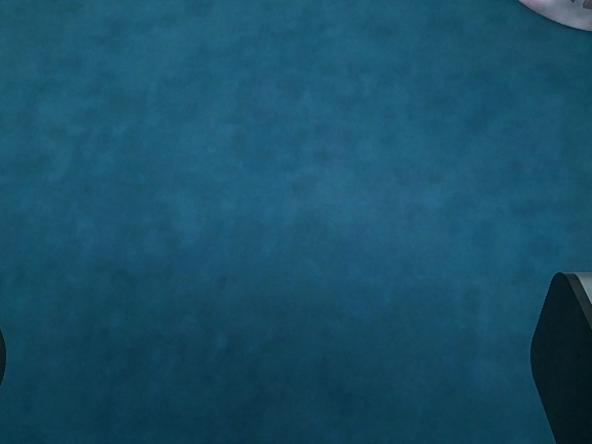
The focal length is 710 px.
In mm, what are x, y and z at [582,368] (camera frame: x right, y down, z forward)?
(39, 20, 96)

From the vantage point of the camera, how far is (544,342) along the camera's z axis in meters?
0.11

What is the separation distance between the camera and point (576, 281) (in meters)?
0.10

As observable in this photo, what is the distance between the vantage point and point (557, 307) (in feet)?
0.34

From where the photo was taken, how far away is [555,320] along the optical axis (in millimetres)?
106

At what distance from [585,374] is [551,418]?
1.5 cm

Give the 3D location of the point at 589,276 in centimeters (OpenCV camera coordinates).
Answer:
(4.2, 0.8, 10.2)

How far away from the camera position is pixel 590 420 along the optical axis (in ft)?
0.31

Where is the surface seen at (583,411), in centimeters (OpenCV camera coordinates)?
(3.9, 2.5, 9.6)

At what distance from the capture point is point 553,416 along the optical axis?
0.349ft

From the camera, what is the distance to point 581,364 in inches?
3.81

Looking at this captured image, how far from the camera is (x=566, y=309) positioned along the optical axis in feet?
0.33

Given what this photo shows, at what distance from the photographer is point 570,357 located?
0.10 meters
